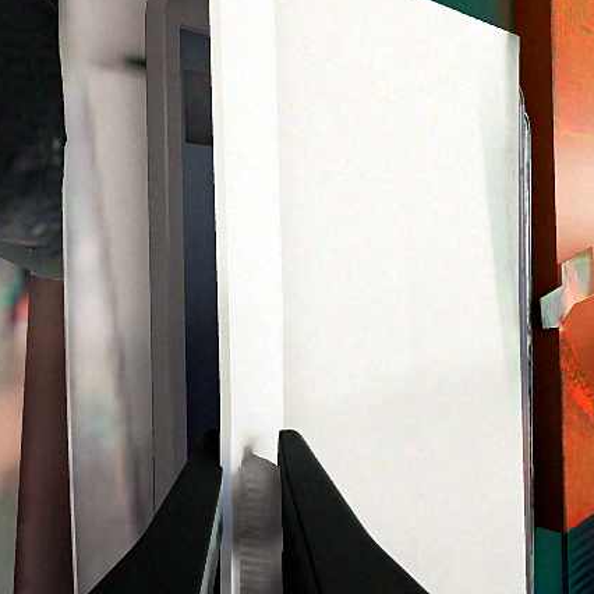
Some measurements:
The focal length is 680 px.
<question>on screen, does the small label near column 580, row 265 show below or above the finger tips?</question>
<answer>The small label near column 580, row 265 appears above the finger tips in the image.</answer>
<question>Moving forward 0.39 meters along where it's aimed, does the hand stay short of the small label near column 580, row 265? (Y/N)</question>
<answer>N</answer>
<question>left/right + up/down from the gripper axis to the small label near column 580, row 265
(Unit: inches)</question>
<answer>Move 5.7 inches right and 2.3 inches down.</answer>
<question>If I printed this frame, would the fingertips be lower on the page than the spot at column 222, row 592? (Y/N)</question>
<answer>N.</answer>
